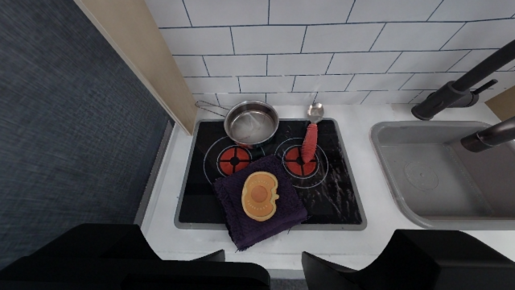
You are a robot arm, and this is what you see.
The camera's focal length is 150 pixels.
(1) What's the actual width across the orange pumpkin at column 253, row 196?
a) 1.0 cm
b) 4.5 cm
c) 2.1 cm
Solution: b) 4.5 cm
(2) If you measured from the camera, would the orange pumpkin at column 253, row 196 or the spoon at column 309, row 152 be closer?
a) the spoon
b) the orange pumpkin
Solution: b) the orange pumpkin
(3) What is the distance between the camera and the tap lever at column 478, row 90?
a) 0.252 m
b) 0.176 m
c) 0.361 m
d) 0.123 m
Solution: a) 0.252 m
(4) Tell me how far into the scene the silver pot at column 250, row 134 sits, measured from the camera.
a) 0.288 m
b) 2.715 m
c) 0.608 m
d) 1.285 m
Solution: a) 0.288 m
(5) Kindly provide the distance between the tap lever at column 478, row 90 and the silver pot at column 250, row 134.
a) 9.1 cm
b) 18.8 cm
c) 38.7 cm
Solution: c) 38.7 cm
